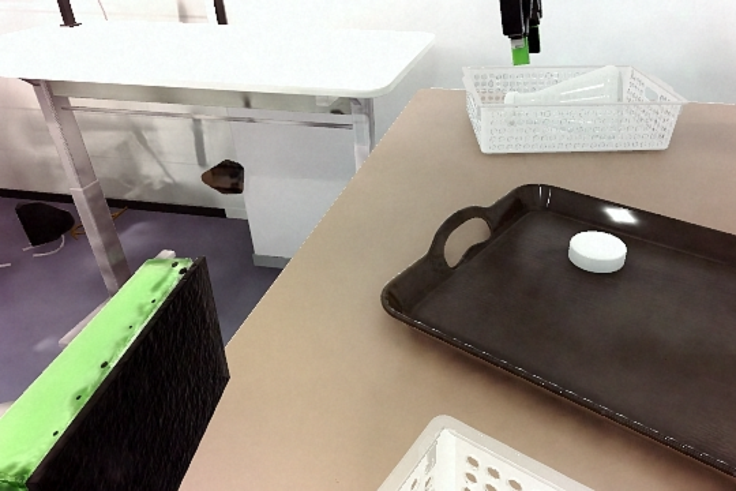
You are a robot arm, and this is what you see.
how far ahead of the gripper tips is the surface at (278, 398) along its axis 21.3 cm
side-to-side offset of the surface at (278, 398) from fingertips 12.1 cm to the left
Find the gripper displacement, left-right and up-down in the camera view, that aligns it with the surface at (383, 420). 4.5 cm to the left, 23.4 cm down
